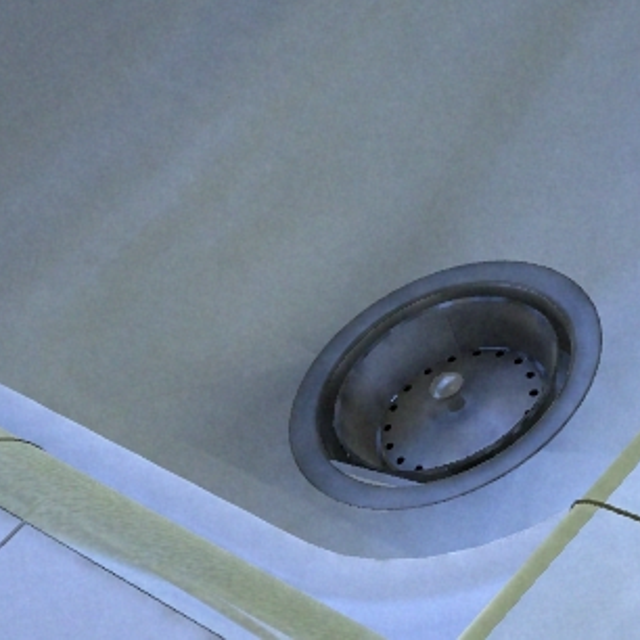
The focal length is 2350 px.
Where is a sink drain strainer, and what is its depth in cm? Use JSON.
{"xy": [356, 335], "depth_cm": 77.2}
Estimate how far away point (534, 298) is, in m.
0.756
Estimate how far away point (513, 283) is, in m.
0.762
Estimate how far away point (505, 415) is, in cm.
73.7
